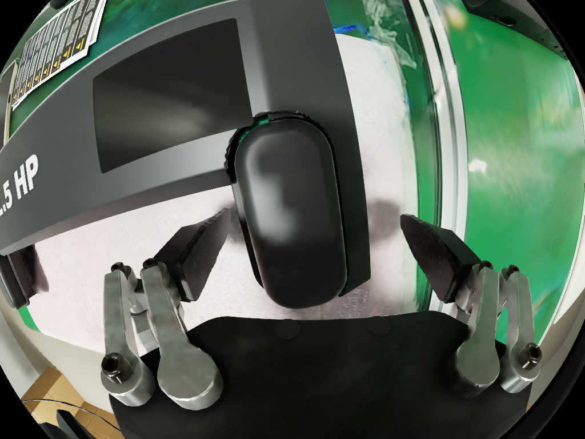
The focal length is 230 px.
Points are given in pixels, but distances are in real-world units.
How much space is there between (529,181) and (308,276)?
1.197 ft

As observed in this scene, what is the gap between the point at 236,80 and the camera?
0.271 feet

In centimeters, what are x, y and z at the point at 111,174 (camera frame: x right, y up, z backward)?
(-9.3, 2.3, -8.8)

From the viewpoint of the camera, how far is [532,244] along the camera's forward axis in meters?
0.223

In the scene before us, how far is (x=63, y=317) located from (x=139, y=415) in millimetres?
367

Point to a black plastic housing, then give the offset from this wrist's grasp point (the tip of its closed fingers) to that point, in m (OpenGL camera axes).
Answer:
[297, 232], offset (-0.012, -0.012, 0.036)

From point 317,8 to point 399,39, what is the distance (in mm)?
121

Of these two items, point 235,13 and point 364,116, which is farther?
point 364,116

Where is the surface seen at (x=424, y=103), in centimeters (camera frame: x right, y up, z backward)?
(12.6, 11.0, -16.9)

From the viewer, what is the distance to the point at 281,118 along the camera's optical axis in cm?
10.6

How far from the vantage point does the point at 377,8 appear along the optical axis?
142 millimetres

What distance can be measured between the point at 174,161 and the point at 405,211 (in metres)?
0.177

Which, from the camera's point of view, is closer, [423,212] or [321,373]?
[321,373]

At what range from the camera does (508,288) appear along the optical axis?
1.74 inches

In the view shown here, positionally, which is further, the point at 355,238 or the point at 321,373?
the point at 355,238

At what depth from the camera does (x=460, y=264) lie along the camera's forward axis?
6.5cm

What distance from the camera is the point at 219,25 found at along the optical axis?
73 millimetres

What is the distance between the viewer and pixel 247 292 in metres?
0.183
